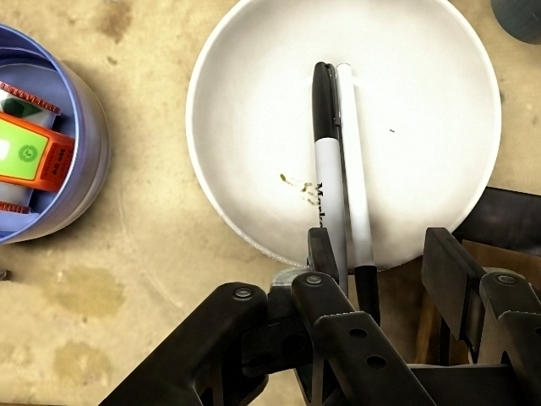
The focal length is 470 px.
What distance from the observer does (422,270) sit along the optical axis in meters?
0.168

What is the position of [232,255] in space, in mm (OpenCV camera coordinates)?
(-21, 29, 260)

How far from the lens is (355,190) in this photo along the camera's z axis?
0.708 feet

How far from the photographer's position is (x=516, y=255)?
0.780 feet

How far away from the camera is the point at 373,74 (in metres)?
0.254

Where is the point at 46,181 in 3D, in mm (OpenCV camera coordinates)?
(-107, -10, 223)

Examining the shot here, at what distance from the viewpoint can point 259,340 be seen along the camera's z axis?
114mm

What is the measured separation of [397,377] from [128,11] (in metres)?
0.254

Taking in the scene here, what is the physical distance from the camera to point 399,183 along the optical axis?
9.80 inches

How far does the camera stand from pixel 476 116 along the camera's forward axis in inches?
8.73

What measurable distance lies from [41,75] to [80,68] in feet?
0.070

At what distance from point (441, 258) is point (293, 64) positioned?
146 mm

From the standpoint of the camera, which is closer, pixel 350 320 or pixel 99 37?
pixel 350 320

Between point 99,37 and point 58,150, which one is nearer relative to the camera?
point 58,150

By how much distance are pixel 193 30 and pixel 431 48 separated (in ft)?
0.427

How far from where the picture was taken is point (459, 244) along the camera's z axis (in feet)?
0.480

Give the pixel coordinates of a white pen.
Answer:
[358,204]
